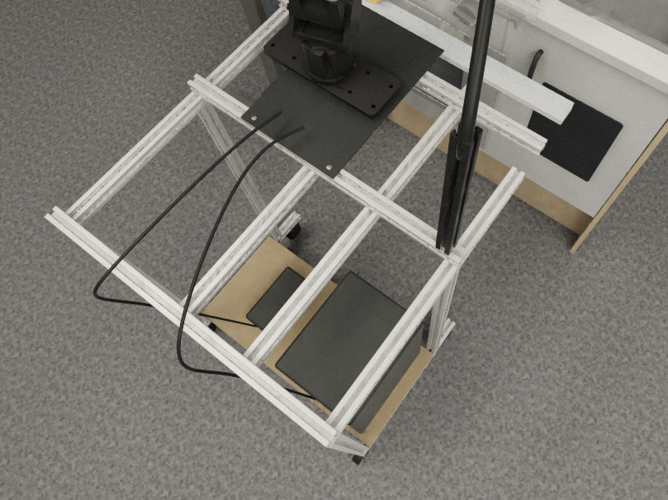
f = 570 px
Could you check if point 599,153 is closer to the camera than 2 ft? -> No
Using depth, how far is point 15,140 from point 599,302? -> Approximately 5.1 ft
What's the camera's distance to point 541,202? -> Approximately 4.4 ft
